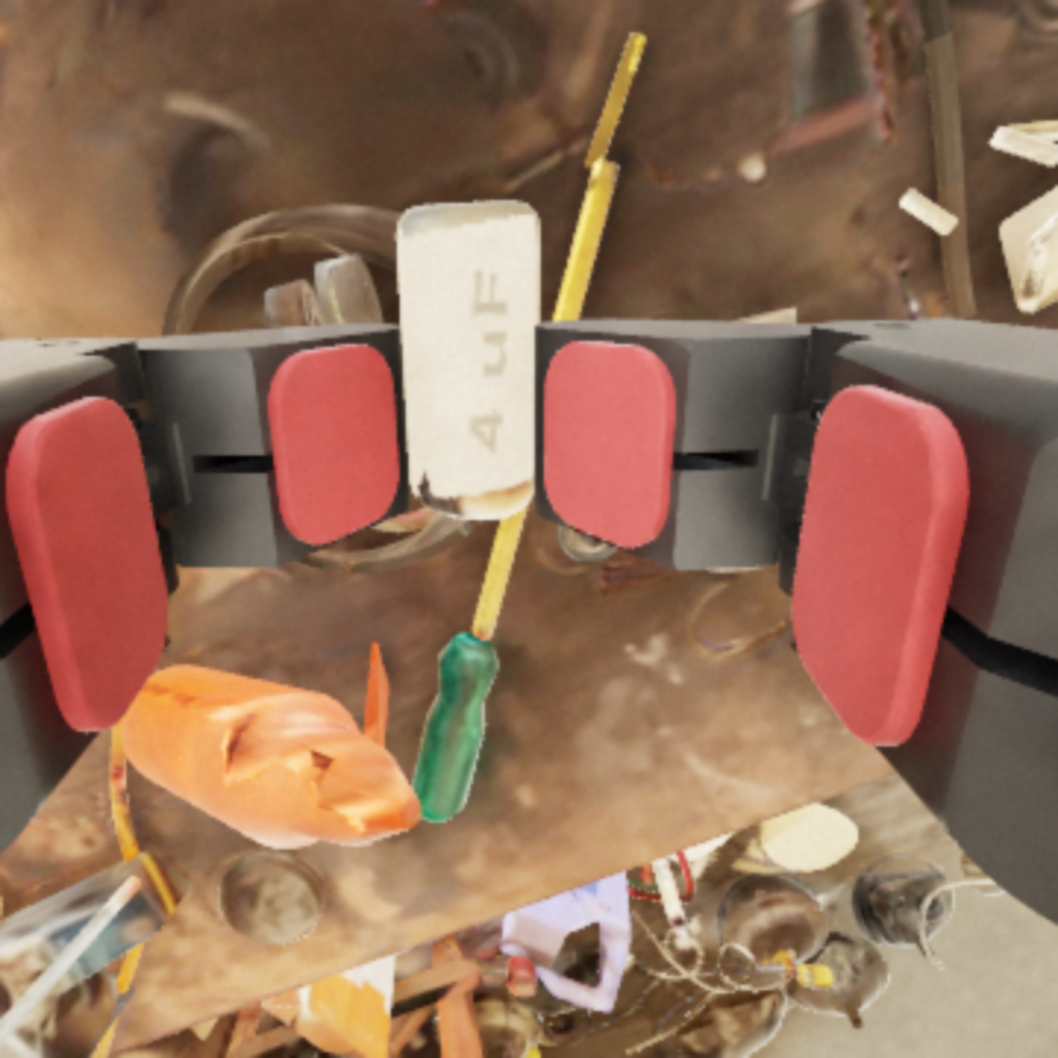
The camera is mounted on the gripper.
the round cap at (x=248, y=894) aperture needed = 47 mm
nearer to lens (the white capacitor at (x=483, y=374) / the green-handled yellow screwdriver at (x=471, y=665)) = the white capacitor
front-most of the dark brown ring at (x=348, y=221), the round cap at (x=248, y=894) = the dark brown ring
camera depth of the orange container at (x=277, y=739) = 210 mm
